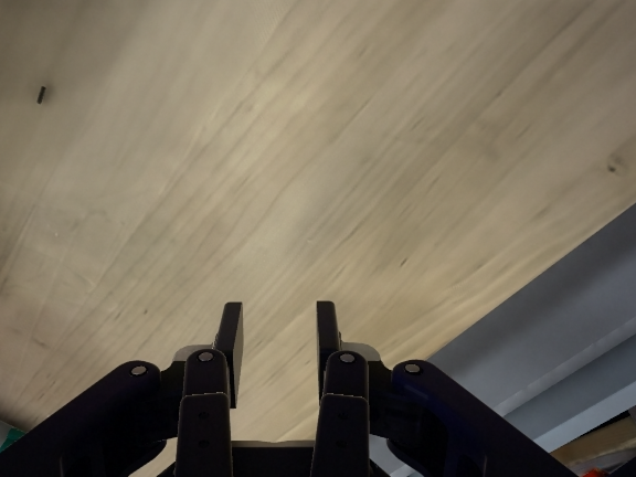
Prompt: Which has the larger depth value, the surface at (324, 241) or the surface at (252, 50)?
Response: the surface at (324, 241)

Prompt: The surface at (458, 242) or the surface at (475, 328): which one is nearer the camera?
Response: the surface at (458, 242)

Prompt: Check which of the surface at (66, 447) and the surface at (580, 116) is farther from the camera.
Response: the surface at (580, 116)

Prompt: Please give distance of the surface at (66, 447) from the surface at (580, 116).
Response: 196mm

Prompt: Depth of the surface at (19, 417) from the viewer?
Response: 287mm

